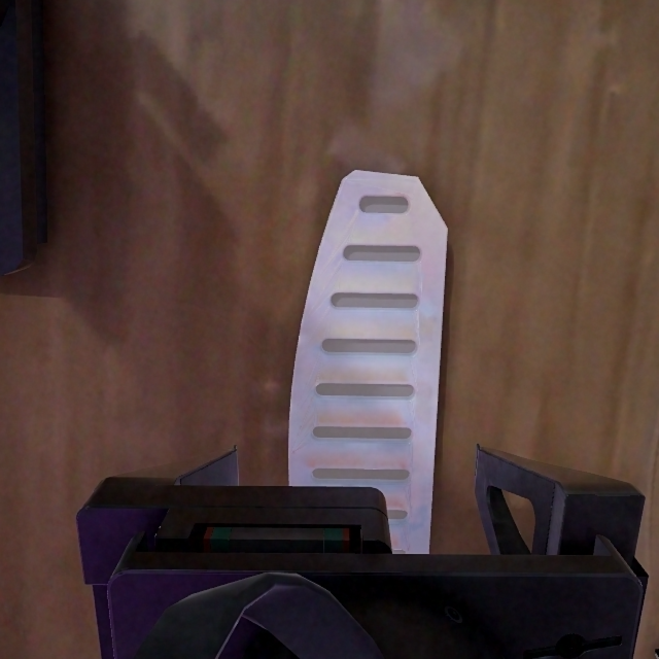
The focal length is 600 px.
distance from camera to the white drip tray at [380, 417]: 23 cm
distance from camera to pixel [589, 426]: 25 cm
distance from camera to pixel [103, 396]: 25 cm
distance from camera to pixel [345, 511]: 13 cm
